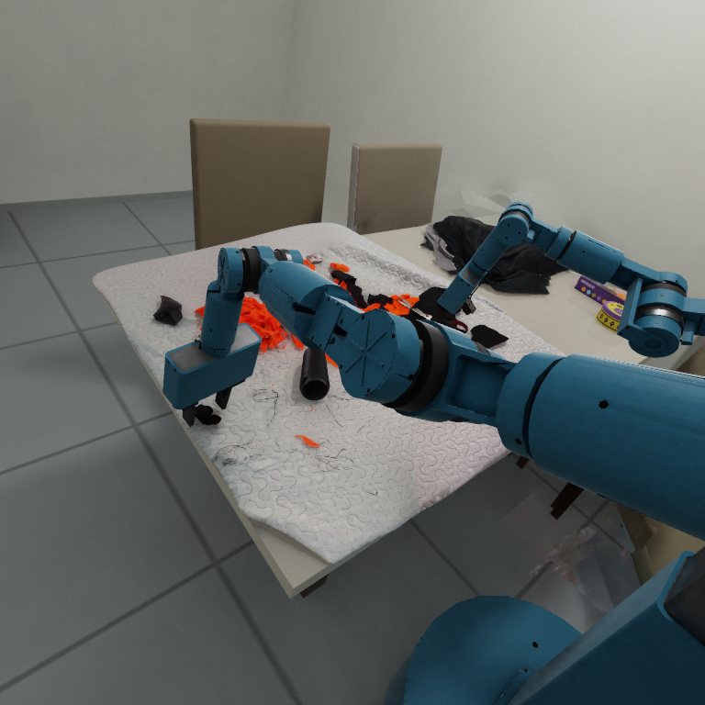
I'd like the distance from the camera to the black thread cone located at column 317, row 376. (Unit: centimetres) Digits only. 86.5
what is distance of the long black fabric strip located at column 356, row 289 to the camera
(Unit: centimetres) Digits only. 114.2
How far back is the black scrap located at column 173, row 307 relative to point column 574, row 455, as seen by the camera, in centimetres? Digits only. 72.4
